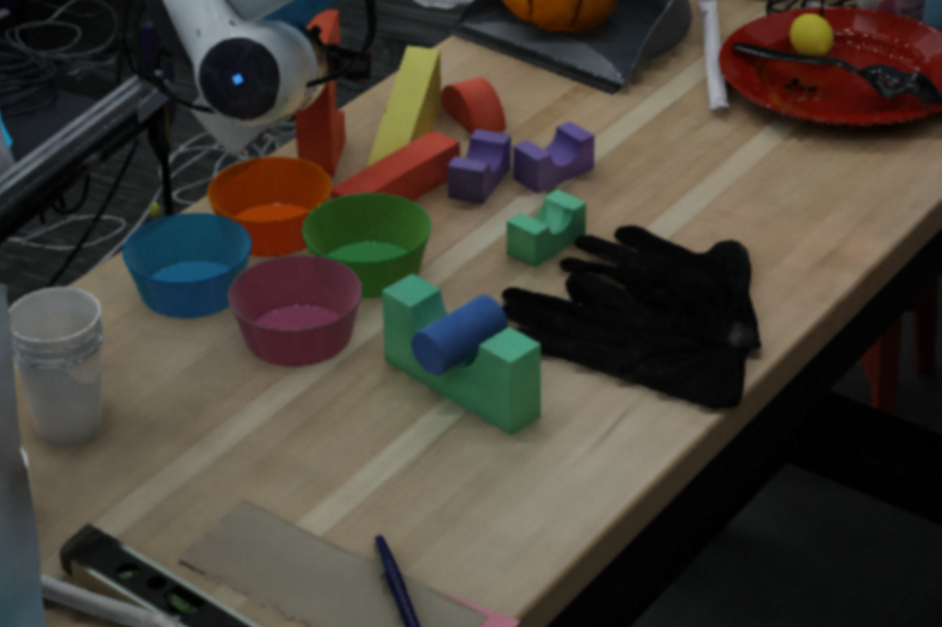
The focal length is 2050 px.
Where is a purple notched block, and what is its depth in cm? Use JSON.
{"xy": [531, 173], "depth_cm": 201.5}
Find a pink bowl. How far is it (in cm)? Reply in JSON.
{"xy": [321, 304], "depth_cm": 187.2}
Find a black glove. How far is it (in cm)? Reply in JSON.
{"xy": [687, 300], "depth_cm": 182.7}
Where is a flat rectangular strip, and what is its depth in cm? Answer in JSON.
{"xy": [345, 589], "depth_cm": 154.9}
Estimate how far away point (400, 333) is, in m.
1.763
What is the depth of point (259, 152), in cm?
399.1
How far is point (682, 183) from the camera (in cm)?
202.0
